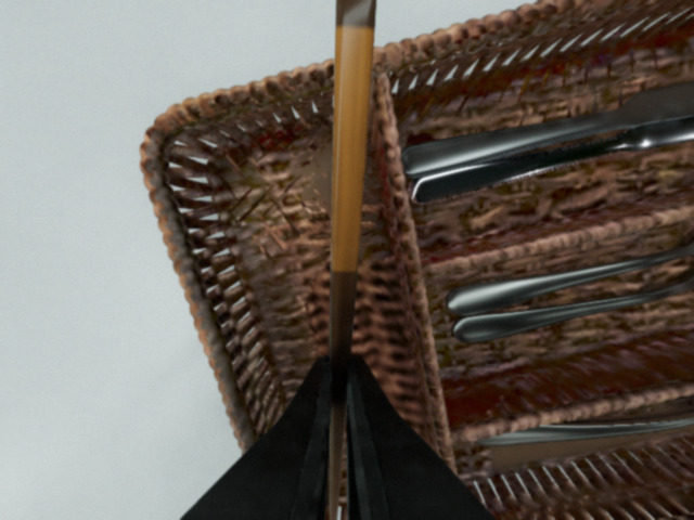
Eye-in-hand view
**I want to know how far the wooden chopstick @ (347, 47) is from the camera.**
about 4.9 cm

**Measure the wooden chopstick @ (347, 47) to pixel (535, 55), straight line.**
about 11.9 cm

**how far the silver knife @ (664, 107) from the silver fork @ (519, 289)**
about 10.8 cm

**Between pixel (527, 22) and pixel (462, 432), which is at greater depth?**
pixel (462, 432)

**How far does the silver fork @ (519, 289) lie from the point of view of this shot?**
about 13.8 cm

**Depth to the silver knife @ (664, 107), please.**
about 12.5 cm

**Compute the depth difference, pixel (452, 412) minus pixel (233, 415).**
about 2.2 cm

**What's the range from the camera to pixel (595, 151)?**
about 12.8 cm

